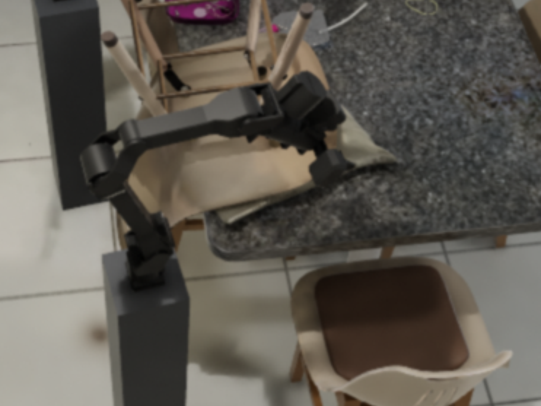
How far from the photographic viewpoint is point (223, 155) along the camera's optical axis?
222.3 cm

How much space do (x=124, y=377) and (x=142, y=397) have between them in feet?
0.396

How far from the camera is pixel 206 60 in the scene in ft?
7.843

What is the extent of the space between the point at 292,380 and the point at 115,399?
0.510m

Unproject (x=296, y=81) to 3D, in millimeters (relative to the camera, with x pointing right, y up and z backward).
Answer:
(42, 195, -1756)

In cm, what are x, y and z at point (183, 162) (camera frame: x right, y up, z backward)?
(-17.8, 8.1, -222.6)

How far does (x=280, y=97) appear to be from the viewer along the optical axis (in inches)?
69.96

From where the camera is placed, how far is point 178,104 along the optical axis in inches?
89.72

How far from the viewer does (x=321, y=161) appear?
6.081ft

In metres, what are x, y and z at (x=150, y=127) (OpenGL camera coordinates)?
(-0.190, 0.120, -1.744)

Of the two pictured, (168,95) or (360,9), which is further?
(360,9)

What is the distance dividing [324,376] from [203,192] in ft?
1.577

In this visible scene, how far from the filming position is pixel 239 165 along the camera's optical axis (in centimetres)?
221.7

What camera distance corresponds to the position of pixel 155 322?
6.945ft

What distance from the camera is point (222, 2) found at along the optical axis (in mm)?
2543

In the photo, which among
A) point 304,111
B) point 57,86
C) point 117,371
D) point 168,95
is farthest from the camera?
point 57,86

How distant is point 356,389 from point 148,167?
616mm

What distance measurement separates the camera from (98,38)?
259.4 centimetres

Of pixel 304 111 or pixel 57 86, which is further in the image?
pixel 57 86

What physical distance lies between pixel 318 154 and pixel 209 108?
8.66 inches

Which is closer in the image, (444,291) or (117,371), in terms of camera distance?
(117,371)

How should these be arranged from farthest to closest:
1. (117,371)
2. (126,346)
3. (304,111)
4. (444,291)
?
(444,291) → (117,371) → (126,346) → (304,111)

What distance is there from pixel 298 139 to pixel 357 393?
64.4cm
